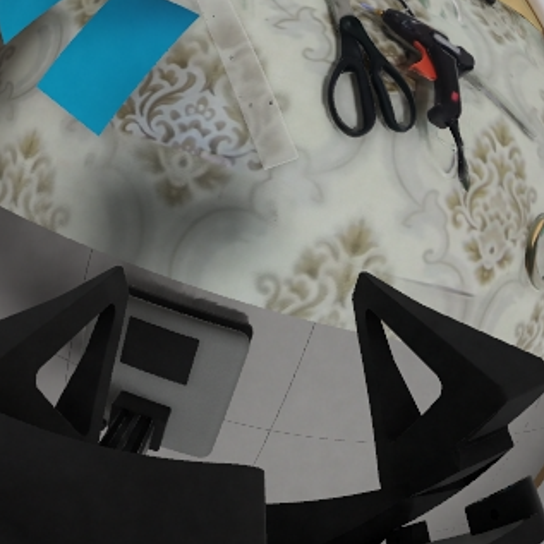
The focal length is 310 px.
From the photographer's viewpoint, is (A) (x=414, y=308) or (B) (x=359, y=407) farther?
(B) (x=359, y=407)

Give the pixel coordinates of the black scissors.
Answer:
(352, 59)

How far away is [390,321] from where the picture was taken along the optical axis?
9.2cm

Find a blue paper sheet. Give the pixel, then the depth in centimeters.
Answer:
[122, 60], 21.0 centimeters

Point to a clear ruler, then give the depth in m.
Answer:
(278, 145), 0.234 m

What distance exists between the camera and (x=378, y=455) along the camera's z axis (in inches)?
3.68

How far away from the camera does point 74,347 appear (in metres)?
0.987

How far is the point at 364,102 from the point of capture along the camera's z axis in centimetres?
22.8

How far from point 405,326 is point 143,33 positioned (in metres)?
0.305

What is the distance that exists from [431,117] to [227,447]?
4.075ft

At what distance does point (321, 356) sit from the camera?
3.539 ft

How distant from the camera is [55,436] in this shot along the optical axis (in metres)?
0.035

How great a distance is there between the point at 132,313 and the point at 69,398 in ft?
2.528

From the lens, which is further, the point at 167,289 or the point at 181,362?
the point at 167,289

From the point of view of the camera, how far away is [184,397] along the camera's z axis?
2.739ft

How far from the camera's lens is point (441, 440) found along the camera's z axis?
0.204 ft

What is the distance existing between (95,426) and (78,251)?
1056 mm

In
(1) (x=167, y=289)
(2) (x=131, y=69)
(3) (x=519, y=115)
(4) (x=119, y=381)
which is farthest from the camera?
(1) (x=167, y=289)

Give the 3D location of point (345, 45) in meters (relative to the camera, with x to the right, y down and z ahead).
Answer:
(0.072, -0.195, 0.219)

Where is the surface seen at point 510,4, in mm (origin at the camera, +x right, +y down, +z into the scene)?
(371, -352, 236)
